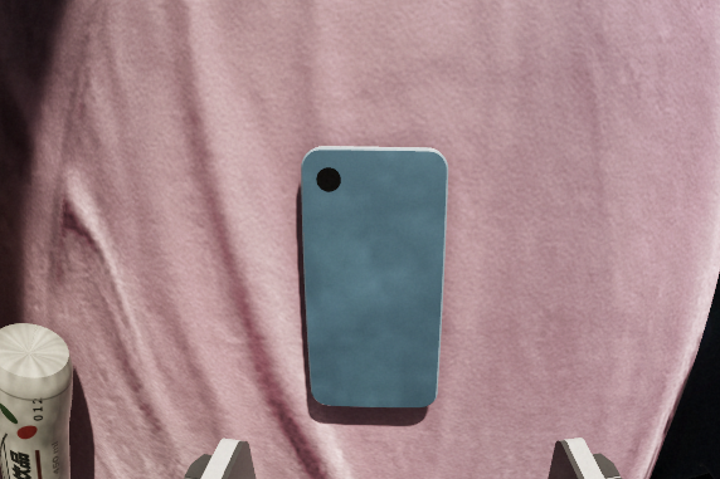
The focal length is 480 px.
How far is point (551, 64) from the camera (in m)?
0.232
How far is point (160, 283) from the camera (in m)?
0.250
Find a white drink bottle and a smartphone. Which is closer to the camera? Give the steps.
White drink bottle: pixel (34, 469), depth ≈ 21.8 cm
Smartphone: pixel (399, 277), depth ≈ 24.1 cm
Compare the depths: 21.8 < 24.1
Closer: white drink bottle
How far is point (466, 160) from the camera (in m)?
0.240
